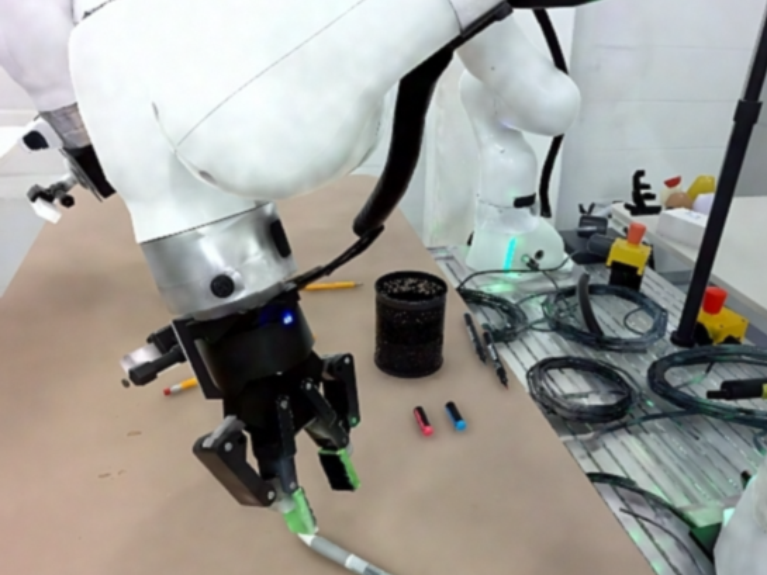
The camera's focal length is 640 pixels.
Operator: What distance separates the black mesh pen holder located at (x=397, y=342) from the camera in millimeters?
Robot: approximately 710 millimeters
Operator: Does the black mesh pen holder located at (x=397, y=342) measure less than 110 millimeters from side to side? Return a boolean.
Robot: true
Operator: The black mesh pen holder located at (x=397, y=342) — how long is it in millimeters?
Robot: approximately 128 millimeters
